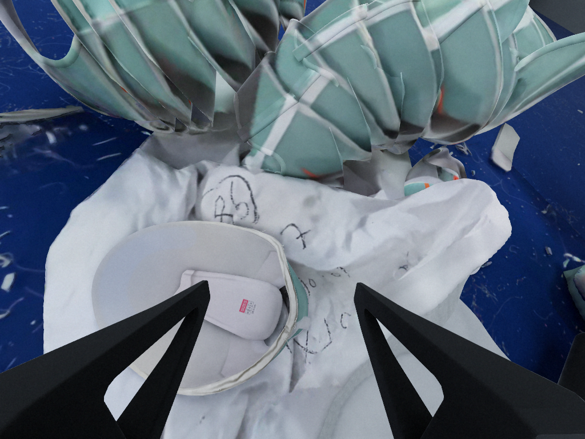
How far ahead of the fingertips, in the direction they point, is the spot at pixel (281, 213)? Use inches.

In the pointing direction, the distance still to close between the jaws and the spot at pixel (281, 213) is 6.2 in.

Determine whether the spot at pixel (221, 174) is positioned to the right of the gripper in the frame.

No.

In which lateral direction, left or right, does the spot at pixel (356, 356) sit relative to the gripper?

With respect to the fingers, the spot at pixel (356, 356) is located on the right.

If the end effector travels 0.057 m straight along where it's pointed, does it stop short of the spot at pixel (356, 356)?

Yes.

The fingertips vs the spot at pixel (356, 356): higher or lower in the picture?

In the picture, the fingertips appear higher than the spot at pixel (356, 356).

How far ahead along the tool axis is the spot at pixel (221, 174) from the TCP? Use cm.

The fingertips would come level with the spot at pixel (221, 174) after a forward move of 20.9 cm.

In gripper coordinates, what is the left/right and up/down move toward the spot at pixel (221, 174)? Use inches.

The in-plane displacement from the gripper axis to the spot at pixel (221, 174) amounts to 4.0 in to the left and 1.6 in up.

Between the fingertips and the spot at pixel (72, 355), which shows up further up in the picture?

The fingertips are further up in the picture.

